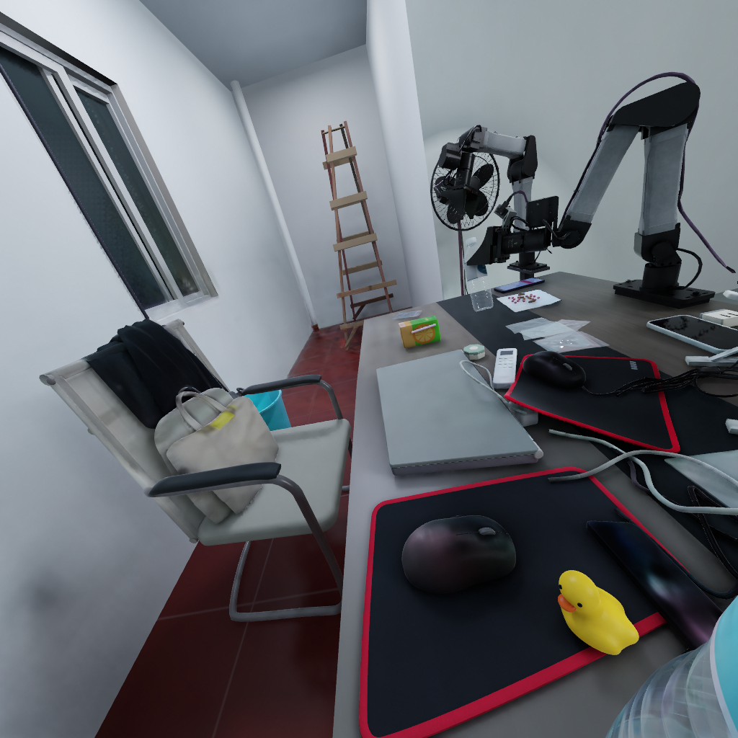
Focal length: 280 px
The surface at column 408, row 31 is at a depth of 1492 mm.
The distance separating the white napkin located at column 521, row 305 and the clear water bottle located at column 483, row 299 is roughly 121 mm.
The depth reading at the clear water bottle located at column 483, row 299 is 888 mm.
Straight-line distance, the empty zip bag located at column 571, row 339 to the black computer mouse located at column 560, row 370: 198 mm.
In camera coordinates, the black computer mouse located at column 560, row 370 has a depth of 486 mm.
